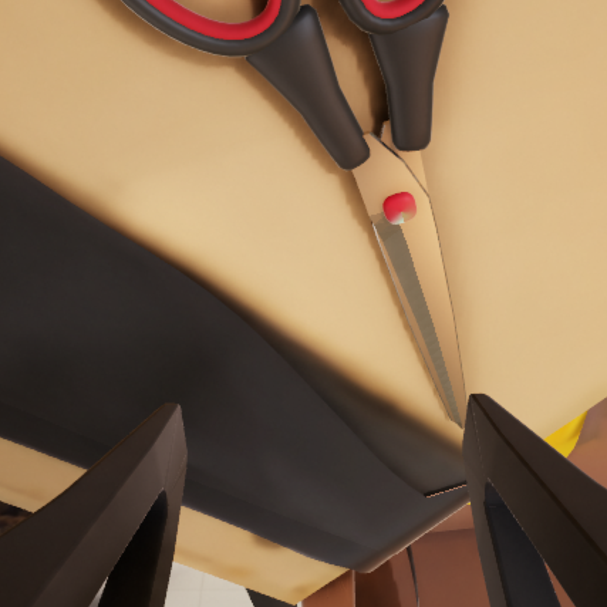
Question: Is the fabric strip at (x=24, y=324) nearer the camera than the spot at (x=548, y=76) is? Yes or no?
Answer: No.

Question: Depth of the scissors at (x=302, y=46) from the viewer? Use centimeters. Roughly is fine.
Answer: 15 centimeters.

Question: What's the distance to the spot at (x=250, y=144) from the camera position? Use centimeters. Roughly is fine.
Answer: 17 centimeters.

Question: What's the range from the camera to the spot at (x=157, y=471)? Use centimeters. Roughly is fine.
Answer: 10 centimeters.

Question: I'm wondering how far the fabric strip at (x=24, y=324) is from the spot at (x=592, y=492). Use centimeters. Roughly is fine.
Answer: 18 centimeters.

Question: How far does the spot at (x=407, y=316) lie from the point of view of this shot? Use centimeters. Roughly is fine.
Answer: 21 centimeters.

